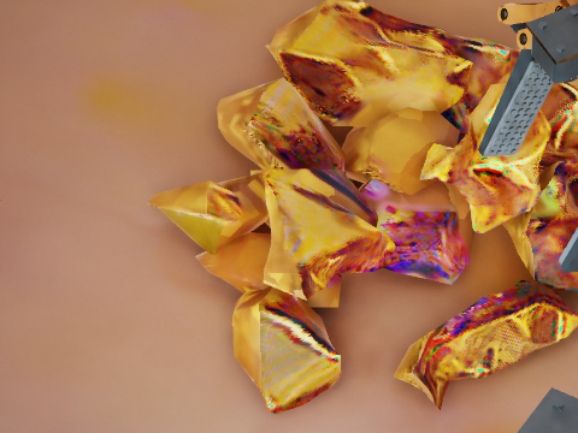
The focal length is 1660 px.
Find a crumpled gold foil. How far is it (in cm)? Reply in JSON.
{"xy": [507, 325], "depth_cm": 88.5}
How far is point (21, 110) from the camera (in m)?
1.013
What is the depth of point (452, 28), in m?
1.077
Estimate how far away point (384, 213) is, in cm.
93.5
